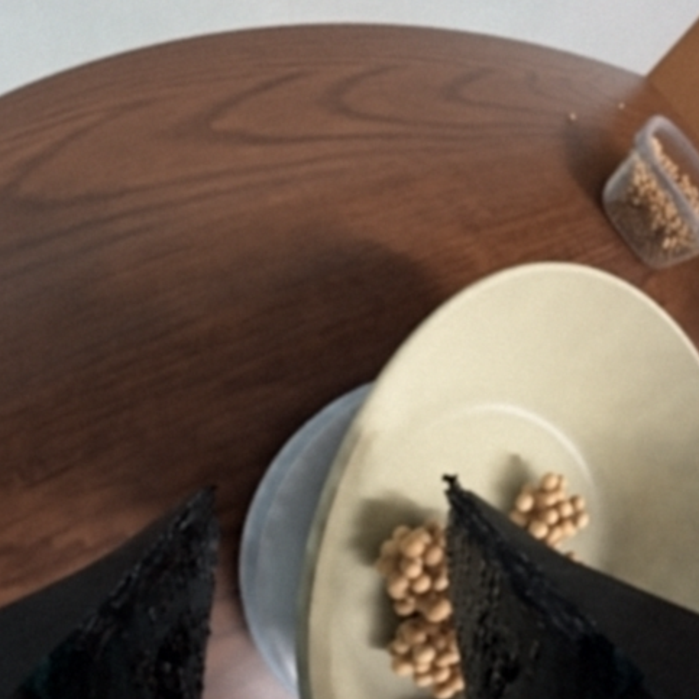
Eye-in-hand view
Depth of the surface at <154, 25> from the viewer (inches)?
8.2 in
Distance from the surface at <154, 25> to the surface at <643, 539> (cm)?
40.5 cm
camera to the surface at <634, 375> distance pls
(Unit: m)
0.131 m
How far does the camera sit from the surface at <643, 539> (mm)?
134 mm
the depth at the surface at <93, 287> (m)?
0.161 m
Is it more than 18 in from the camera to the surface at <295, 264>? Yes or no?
no
